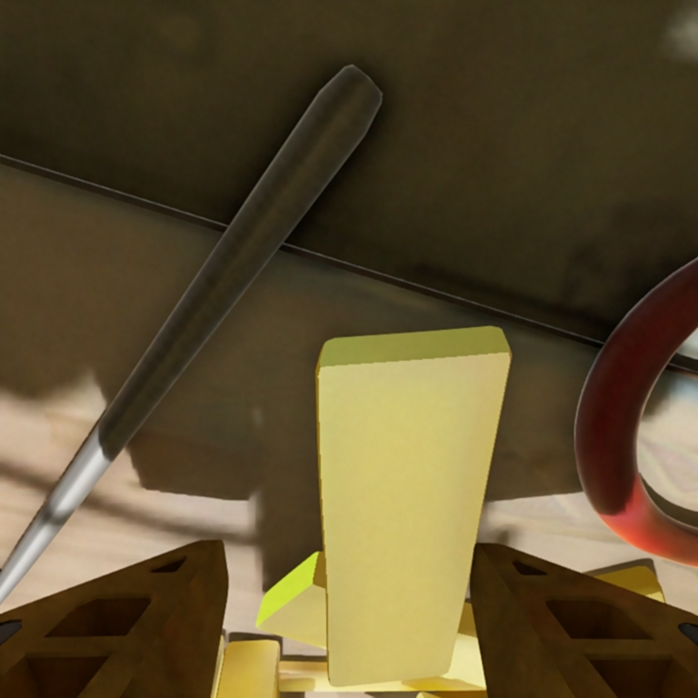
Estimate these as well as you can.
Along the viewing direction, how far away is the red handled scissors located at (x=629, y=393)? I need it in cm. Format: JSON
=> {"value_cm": 7.5}
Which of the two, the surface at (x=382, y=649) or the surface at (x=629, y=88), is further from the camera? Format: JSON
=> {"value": "surface at (x=382, y=649)"}
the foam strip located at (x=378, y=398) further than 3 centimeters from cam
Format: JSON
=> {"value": true}
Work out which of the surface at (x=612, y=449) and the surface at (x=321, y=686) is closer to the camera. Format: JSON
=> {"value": "surface at (x=612, y=449)"}
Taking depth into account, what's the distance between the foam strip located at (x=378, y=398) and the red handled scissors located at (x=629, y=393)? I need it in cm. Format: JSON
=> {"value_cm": 4.3}
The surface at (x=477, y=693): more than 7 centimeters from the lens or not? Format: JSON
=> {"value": true}
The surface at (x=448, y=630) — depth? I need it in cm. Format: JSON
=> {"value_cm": 10.2}
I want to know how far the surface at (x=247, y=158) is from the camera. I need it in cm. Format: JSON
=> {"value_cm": 6.5}
